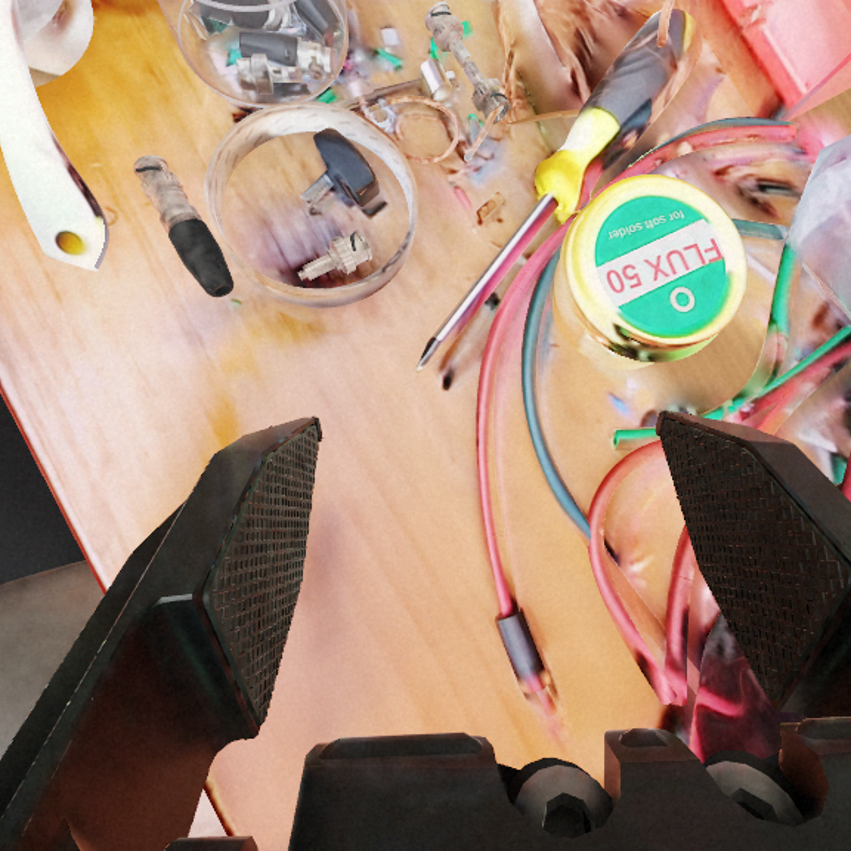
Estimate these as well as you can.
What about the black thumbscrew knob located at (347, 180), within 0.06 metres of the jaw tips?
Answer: Nope
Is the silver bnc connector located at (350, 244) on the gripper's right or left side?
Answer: The answer is left.
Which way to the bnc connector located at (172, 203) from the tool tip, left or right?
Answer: Pretty sure it's left.
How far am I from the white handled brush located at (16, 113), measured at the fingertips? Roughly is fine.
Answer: Distance is 0.22 metres.
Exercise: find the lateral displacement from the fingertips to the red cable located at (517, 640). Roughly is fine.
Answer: That's 0.02 metres right.
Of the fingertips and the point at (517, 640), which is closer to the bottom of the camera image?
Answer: The point at (517, 640) is nearer the bottom of the camera image than the fingertips.
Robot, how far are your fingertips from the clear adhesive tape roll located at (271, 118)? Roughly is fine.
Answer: 0.18 metres, roughly.
